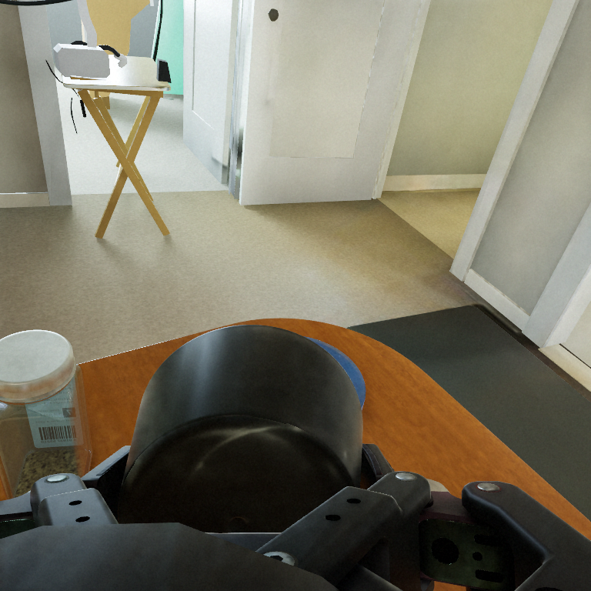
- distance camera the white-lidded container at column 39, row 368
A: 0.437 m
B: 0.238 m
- B
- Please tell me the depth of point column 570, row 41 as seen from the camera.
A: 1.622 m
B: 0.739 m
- A
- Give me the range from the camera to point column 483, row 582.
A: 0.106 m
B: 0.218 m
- A
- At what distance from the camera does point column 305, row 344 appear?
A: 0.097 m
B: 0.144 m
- B
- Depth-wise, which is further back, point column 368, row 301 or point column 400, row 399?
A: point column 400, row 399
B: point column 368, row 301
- B
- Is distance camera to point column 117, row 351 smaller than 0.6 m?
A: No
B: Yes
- A
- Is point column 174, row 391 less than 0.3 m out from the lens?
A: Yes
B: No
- A
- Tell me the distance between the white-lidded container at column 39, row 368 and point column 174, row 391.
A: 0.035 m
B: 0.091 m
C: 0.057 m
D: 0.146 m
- D
